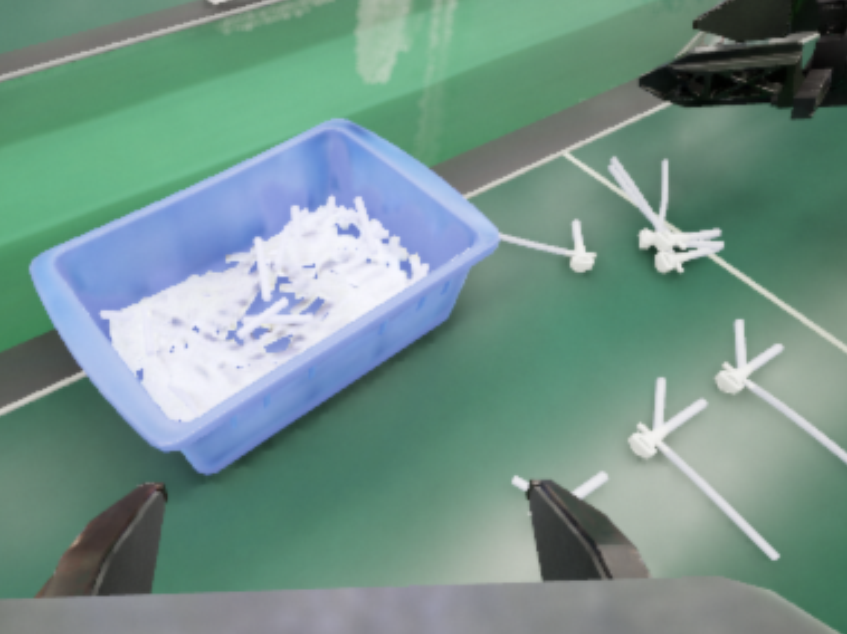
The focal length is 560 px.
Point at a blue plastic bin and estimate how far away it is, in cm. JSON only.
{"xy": [338, 159], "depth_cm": 35.0}
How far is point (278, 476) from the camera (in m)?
0.281
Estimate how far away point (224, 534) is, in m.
0.265
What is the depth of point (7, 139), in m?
0.439
